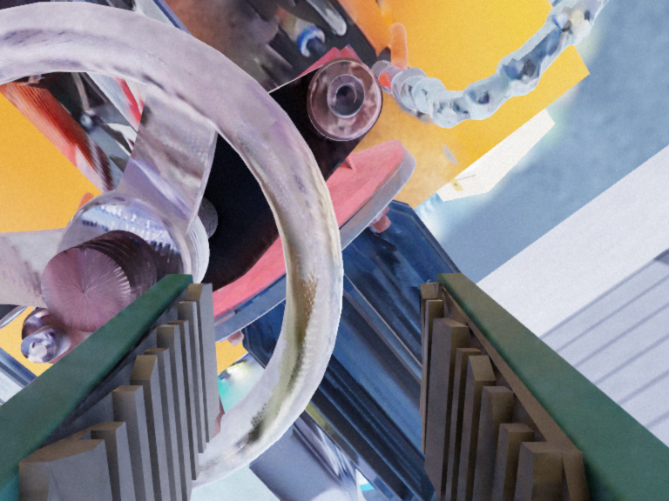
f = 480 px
If you measured straight from pixel (123,340) to pixel (22,494) with a ruler, what would you get? (in m) -> about 0.02 m
Is pixel (534,52) further away from the camera than pixel (123,340)? -> yes
What is the distance between pixel (536,131) and pixel (294,190), measured point to point? (in m) -> about 0.53 m
Tell me how far into the scene pixel (190,465) sits, measured from the camera. (in m) -> about 0.06 m
From this vantage point, how far off is pixel (22,494)? (in m) -> about 0.03 m
From the camera's viewpoint, is pixel (536,131) closer in than pixel (294,190)? -> no
distance from camera to pixel (447,450)? (in m) -> about 0.06 m
What's the distance between pixel (534,52) and pixel (447,450)? (in m) -> about 0.20 m
